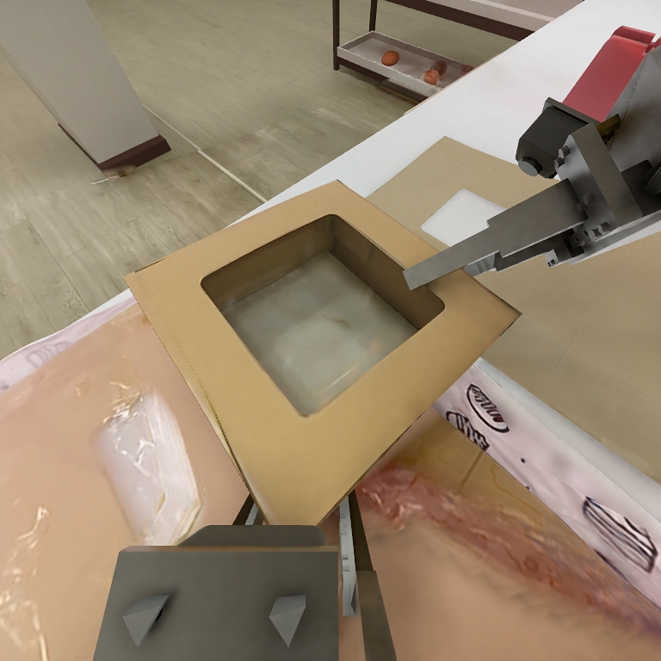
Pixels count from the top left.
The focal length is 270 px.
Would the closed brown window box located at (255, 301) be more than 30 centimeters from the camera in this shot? No.
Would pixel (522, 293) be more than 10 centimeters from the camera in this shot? Yes.
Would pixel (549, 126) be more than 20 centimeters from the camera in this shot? No.
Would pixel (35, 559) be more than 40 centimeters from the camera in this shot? No.
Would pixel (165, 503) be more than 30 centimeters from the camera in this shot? No.
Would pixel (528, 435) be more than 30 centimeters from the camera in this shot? No.
